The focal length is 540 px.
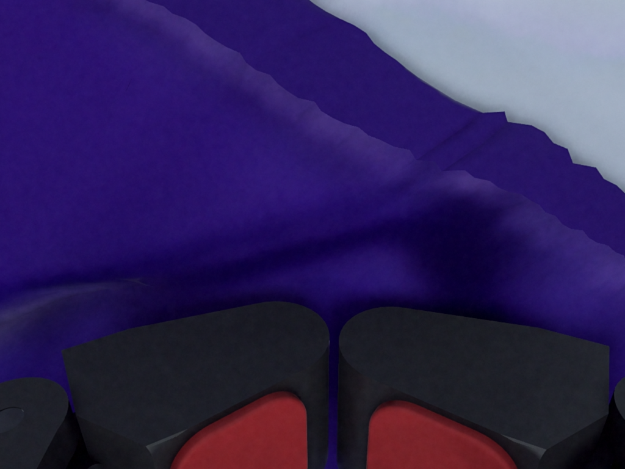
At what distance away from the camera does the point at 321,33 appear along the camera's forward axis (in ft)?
0.472

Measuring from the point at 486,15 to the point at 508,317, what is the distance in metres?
0.086

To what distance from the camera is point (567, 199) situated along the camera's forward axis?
0.141 meters

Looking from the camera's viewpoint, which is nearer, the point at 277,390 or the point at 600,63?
the point at 277,390

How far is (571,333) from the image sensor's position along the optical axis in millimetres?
140

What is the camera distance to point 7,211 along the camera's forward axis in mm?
139

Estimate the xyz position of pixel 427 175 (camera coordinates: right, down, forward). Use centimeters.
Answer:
(2.8, -1.4, 12.9)

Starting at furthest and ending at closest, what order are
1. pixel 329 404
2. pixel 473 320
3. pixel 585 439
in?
1. pixel 329 404
2. pixel 473 320
3. pixel 585 439

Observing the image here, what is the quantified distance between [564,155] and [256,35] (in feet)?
0.290

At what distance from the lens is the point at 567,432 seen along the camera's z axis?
0.315 ft

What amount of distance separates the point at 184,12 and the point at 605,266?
124 millimetres

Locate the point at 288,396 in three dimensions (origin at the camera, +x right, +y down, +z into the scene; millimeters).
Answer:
(-5, 32, 108)

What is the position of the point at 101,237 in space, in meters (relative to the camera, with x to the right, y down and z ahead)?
(-0.054, 0.001, 0.138)

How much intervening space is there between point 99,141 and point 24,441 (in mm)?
72

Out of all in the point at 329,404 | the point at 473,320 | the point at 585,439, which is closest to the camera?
the point at 585,439

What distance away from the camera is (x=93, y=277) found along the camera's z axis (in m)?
0.141

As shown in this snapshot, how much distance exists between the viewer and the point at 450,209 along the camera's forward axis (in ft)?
0.438

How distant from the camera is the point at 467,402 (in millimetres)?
102

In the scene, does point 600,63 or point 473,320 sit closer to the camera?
point 473,320

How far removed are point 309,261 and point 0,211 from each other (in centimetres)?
8.0

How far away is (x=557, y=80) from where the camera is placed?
15.7 cm

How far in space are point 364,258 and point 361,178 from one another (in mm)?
22

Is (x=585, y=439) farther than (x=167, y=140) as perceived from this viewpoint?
No
